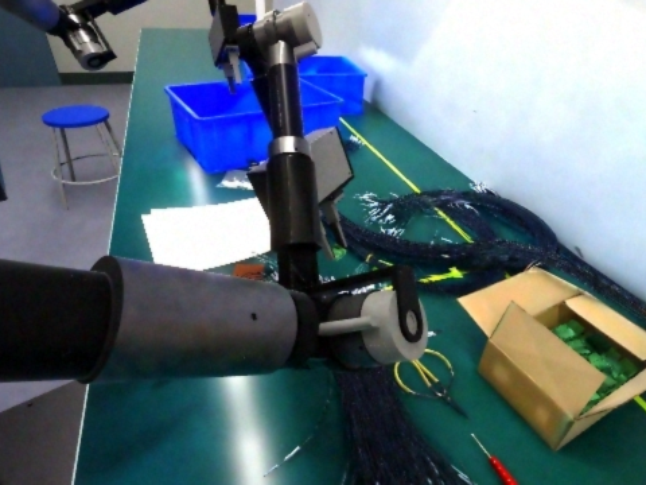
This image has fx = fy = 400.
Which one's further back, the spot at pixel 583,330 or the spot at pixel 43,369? spot at pixel 583,330
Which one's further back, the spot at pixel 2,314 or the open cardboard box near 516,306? open cardboard box near 516,306
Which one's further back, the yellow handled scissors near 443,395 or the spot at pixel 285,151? yellow handled scissors near 443,395
